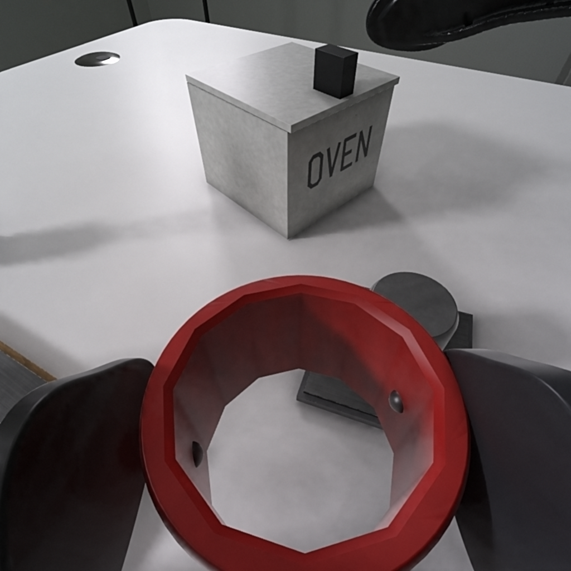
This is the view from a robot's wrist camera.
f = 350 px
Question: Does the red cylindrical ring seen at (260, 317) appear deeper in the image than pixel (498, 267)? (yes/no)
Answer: No

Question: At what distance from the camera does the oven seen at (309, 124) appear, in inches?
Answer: 8.8 inches

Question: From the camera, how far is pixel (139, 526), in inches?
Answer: 6.3 inches

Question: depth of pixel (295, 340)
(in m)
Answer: 0.101 metres

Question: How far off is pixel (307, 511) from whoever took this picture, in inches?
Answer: 6.5 inches

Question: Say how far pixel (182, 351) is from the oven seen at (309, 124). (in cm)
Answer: 19.2 centimetres

